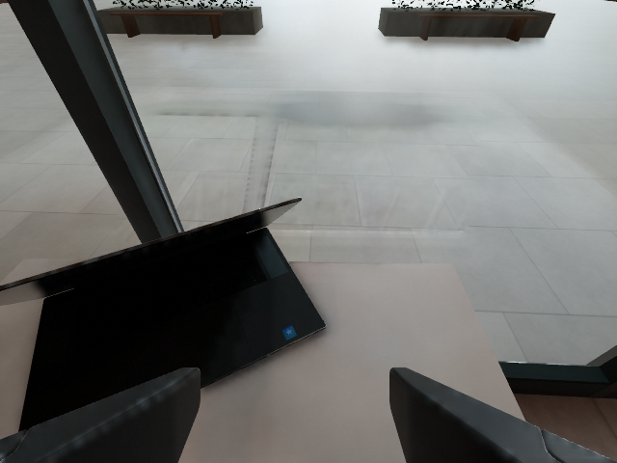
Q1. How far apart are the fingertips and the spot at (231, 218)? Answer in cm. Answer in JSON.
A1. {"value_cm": 26.2}

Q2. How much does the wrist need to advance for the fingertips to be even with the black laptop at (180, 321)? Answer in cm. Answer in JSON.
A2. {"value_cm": 34.8}

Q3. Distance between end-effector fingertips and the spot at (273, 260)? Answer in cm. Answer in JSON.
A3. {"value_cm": 44.0}

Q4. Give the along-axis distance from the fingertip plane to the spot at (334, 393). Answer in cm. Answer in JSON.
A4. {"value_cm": 29.4}

